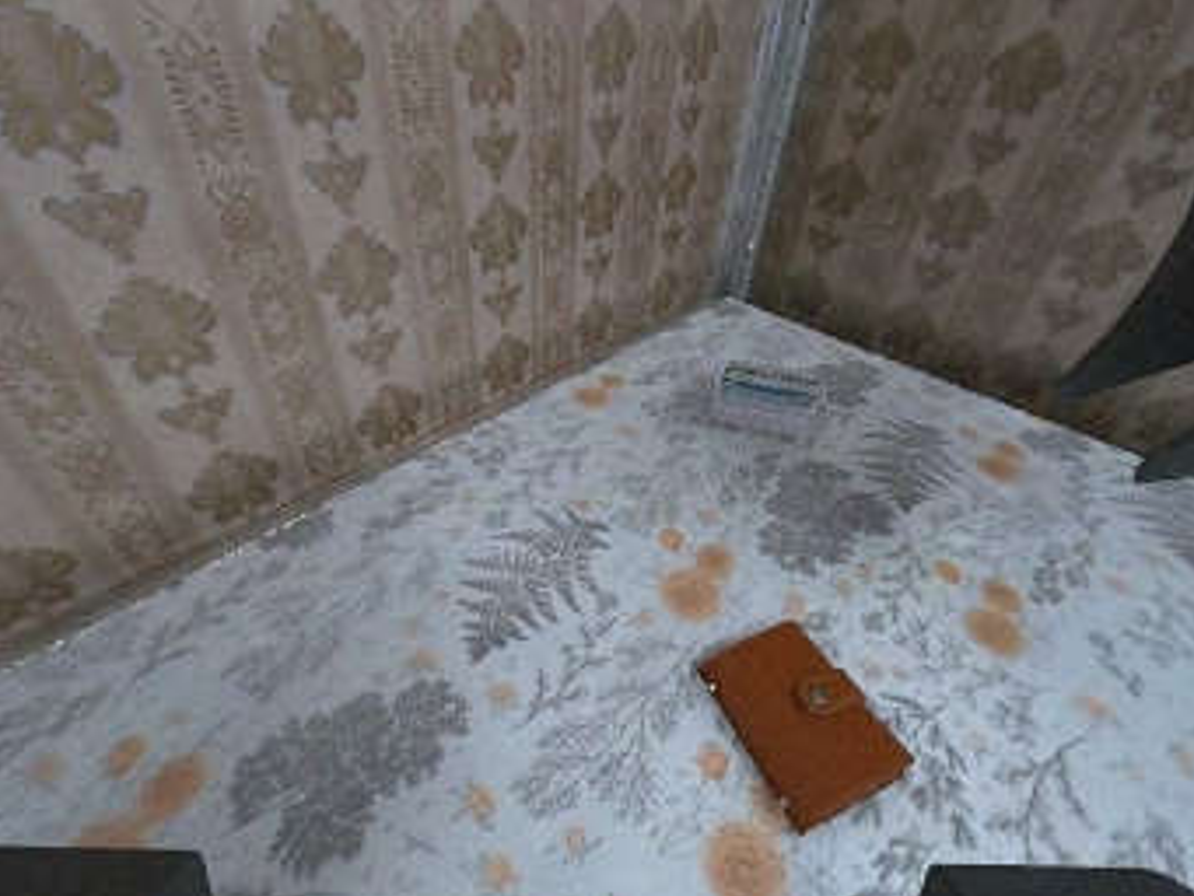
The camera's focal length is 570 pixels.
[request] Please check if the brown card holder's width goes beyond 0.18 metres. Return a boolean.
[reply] false
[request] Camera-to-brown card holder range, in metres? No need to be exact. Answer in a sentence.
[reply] In this image, the depth of the brown card holder is roughly 0.35 metres.
